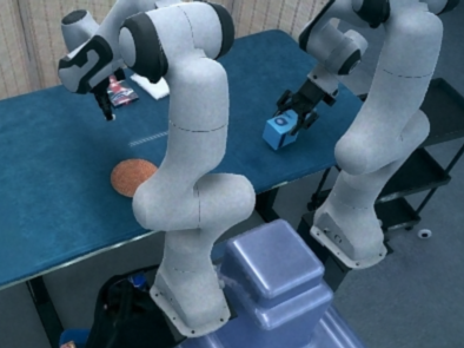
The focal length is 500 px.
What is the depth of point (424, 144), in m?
1.780
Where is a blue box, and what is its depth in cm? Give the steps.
Pixel: (289, 119)
Opposite edges: (275, 117), (289, 143)
Span in the image = √((289 - 275)² + (143 - 117)²) = 30 px
Real span ≈ 9.8 cm
Depth = focal length × real span / span in the image = 500 × 9.8 / 30 = 163.3 cm
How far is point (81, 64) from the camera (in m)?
1.117
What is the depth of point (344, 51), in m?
1.367
